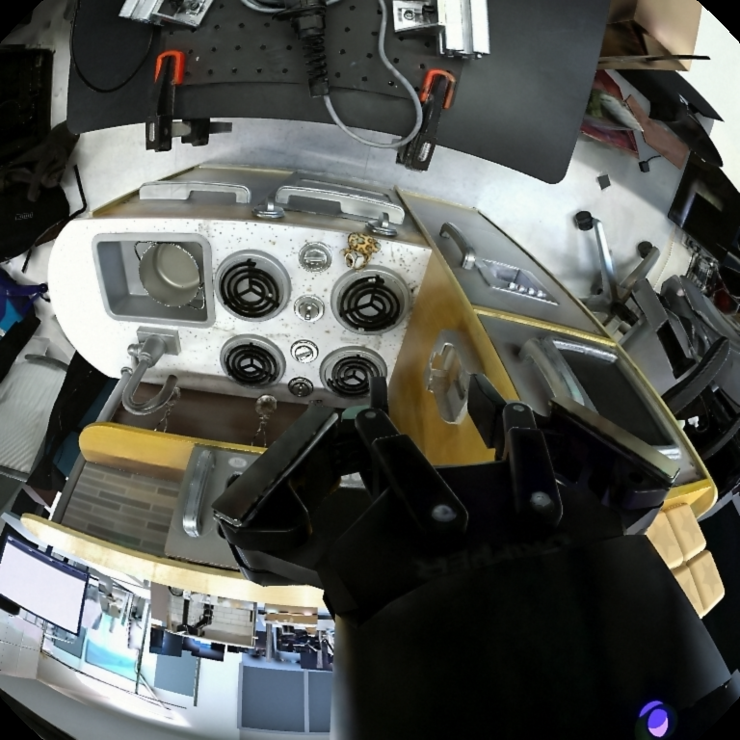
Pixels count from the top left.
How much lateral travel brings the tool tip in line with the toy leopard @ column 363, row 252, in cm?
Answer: Left by 3.6 centimetres
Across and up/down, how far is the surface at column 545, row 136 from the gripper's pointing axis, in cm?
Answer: Right by 16.5 centimetres, then up by 20.7 centimetres
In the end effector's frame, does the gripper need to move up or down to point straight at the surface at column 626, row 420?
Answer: Down
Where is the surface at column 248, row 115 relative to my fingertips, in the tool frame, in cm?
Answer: Left by 15.0 centimetres, then up by 21.3 centimetres, then forward by 18.0 centimetres
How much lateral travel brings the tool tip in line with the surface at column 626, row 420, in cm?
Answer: Right by 24.0 centimetres
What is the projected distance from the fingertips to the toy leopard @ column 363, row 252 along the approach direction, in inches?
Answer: 14.4 inches
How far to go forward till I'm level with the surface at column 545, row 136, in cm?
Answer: 19.6 centimetres
